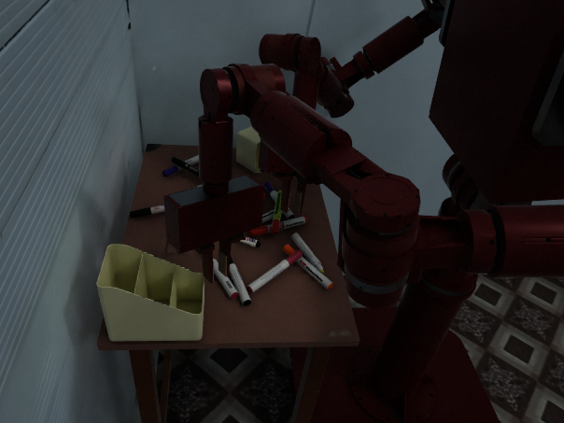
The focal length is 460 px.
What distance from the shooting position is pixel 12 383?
21.17 inches

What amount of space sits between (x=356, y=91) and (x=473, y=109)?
71.4 cm

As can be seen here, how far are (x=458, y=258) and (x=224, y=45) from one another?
3.412ft

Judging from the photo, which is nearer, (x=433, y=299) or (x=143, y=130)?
(x=433, y=299)

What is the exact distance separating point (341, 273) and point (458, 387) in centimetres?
71.5

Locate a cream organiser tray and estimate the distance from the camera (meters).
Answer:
[138, 279], 0.708 meters

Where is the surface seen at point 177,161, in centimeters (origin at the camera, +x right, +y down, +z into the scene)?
(-24.5, -11.9, 109.4)

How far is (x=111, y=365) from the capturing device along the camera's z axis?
1071 mm

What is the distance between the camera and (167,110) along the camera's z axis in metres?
1.400

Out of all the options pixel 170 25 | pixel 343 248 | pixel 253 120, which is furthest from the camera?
pixel 170 25

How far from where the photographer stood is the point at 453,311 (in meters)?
1.033

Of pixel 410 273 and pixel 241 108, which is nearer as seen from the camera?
pixel 410 273

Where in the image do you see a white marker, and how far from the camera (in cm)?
[268, 274], 85.8 cm

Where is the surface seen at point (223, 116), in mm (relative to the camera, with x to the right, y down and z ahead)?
(-76, -123, 603)

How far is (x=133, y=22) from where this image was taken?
1229mm

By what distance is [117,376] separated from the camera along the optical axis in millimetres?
1137

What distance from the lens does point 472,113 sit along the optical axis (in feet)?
2.510

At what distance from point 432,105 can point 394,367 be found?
2.203ft

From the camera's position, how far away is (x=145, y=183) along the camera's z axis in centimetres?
106.8
